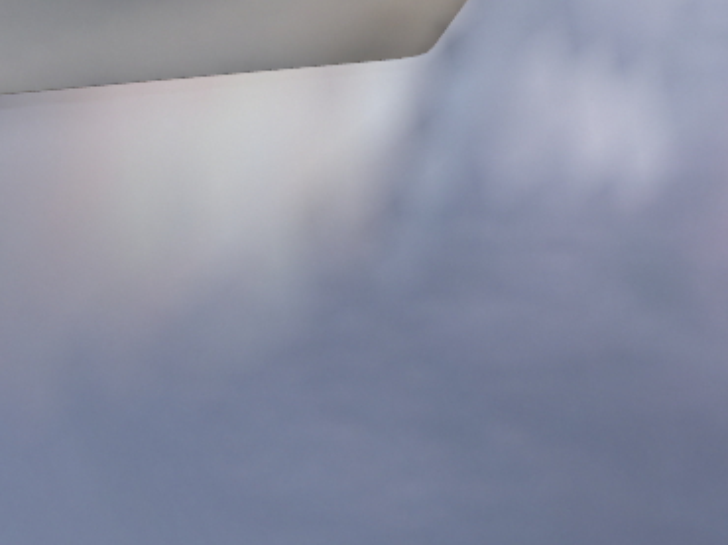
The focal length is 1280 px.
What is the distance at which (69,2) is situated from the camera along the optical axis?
101 mm

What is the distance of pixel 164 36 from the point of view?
0.111 metres

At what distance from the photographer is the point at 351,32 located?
128 millimetres

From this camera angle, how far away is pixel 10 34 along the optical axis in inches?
3.94

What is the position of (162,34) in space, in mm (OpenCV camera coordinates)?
(-18, -21, 111)

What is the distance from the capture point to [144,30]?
0.358 ft

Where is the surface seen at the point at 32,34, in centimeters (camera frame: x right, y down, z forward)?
(-2.7, -1.9, 10.1)

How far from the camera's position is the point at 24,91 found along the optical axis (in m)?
0.106

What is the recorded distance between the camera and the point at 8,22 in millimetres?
99

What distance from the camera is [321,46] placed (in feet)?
0.417

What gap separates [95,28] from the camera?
105 millimetres

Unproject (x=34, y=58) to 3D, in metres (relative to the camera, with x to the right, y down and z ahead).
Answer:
(-0.027, -0.018, 0.104)
